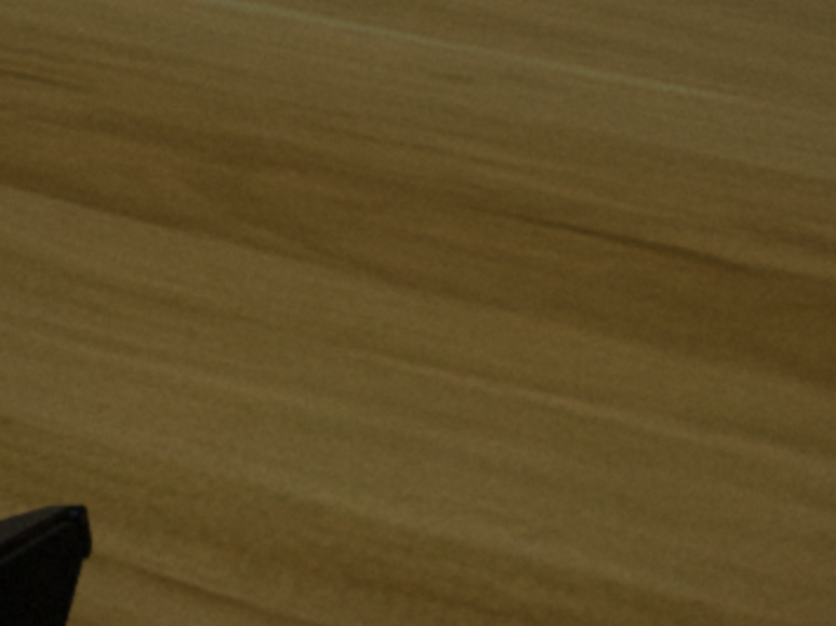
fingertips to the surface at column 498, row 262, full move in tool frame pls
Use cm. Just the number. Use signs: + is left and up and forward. -0.4, -3.3, 14.6
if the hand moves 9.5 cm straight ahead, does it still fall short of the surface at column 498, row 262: Yes.
